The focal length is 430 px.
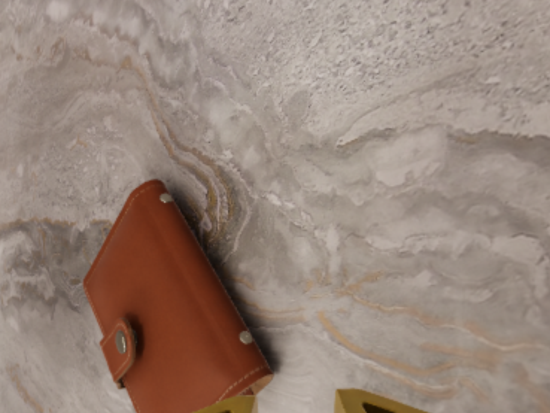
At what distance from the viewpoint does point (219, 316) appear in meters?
0.166

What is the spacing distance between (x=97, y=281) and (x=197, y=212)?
0.064 metres

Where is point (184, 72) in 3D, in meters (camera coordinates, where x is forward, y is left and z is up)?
(0.216, 0.040, 0.059)

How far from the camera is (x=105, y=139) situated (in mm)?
261

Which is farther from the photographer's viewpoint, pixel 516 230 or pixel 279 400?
pixel 279 400

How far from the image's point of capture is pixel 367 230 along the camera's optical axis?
14.2cm

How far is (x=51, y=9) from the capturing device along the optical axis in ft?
1.042

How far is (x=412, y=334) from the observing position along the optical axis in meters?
0.127

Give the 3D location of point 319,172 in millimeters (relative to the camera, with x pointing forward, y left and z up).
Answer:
(157, -17, 11)

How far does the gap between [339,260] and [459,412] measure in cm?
6.1

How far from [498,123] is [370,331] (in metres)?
0.073

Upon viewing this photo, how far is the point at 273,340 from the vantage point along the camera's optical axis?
16.4cm

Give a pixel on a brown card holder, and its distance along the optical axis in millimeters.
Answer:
[128, 287], 196 millimeters

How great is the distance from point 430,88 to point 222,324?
109mm

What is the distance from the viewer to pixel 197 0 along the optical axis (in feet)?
0.699

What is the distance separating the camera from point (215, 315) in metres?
0.166
